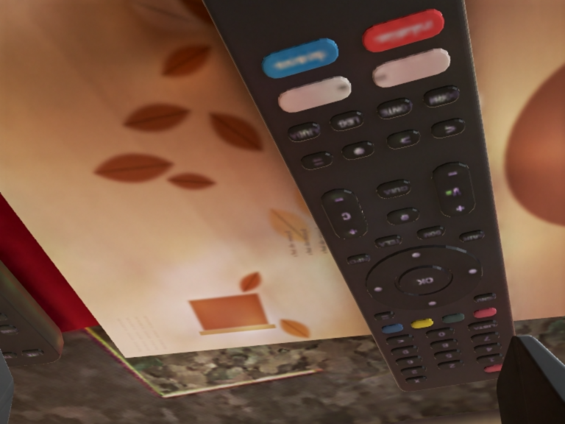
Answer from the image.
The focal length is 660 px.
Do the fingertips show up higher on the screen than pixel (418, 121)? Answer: Nope
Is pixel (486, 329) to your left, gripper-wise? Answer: Nope
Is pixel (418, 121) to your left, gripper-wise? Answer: Nope
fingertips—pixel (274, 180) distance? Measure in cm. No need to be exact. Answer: 9
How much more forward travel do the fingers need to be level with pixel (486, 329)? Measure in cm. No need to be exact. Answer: 8
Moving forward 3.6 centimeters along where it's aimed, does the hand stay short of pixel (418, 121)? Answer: Yep
